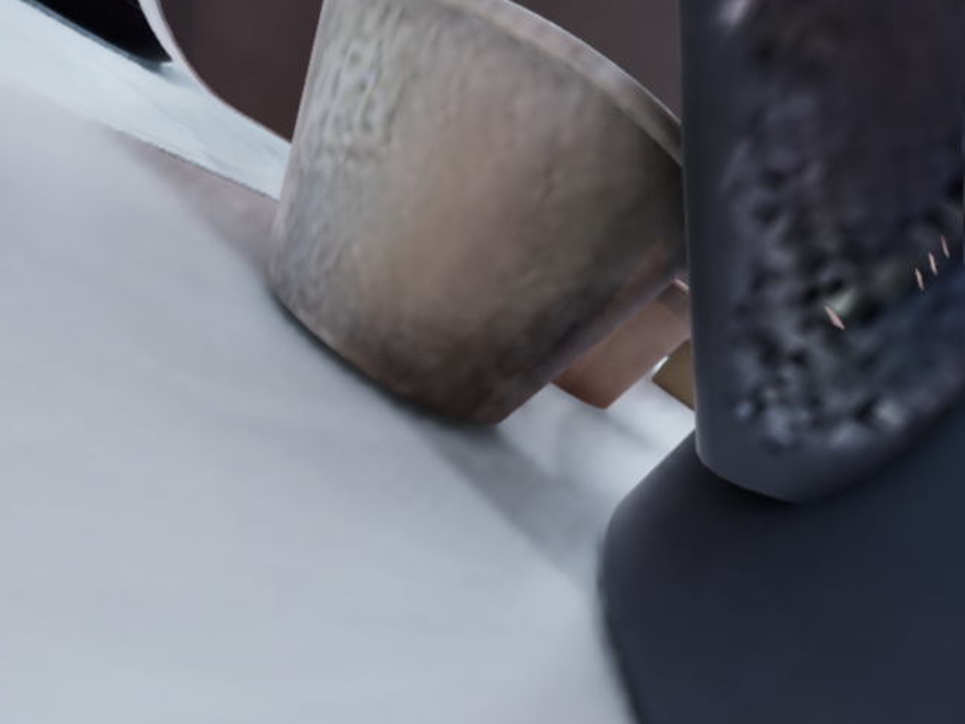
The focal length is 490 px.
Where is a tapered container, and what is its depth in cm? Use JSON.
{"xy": [493, 280], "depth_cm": 6.9}
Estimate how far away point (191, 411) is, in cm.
4.9
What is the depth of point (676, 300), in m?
0.146
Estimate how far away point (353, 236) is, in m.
0.072
